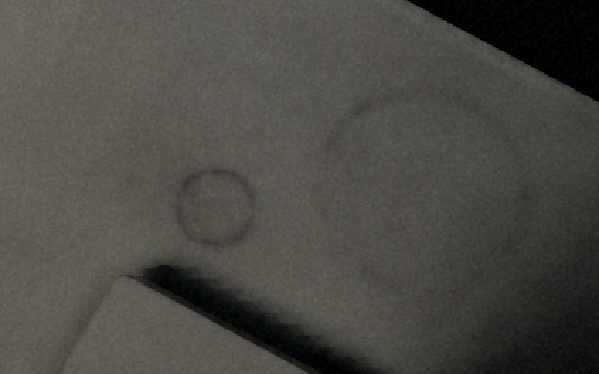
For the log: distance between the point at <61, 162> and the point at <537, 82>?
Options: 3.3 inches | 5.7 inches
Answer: 5.7 inches
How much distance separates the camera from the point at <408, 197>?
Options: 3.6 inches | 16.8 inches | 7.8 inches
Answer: 7.8 inches
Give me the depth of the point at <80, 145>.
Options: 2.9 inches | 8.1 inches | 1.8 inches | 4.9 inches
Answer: 8.1 inches
